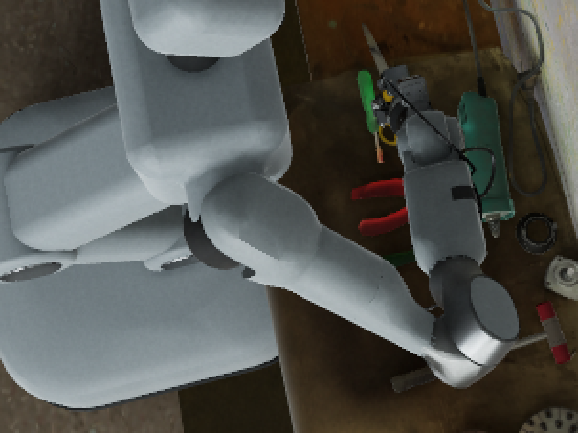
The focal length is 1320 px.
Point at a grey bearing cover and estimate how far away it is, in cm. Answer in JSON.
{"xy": [577, 276], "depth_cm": 214.2}
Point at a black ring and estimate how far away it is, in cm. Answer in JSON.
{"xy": [523, 227], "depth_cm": 218.1}
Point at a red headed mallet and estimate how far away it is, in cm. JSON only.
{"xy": [554, 340], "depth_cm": 211.9}
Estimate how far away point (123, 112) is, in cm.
158.8
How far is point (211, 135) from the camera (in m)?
1.56
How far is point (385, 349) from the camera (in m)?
2.14
